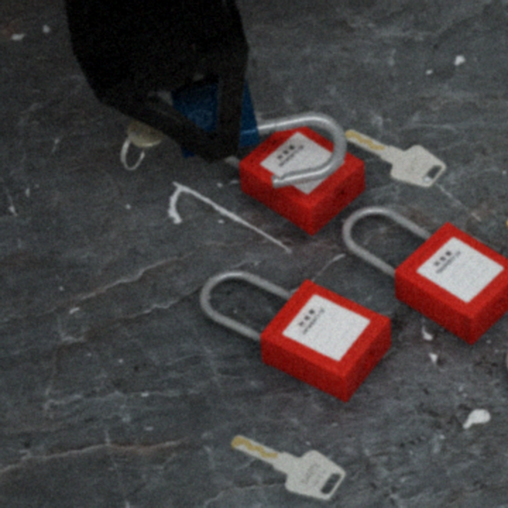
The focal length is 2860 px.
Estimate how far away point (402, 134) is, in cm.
136.1
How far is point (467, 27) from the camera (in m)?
1.407
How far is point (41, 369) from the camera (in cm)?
127.0
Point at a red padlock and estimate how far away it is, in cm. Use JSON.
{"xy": [336, 326], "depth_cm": 125.8}
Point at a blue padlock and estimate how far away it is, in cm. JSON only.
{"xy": [258, 127], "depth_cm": 125.0}
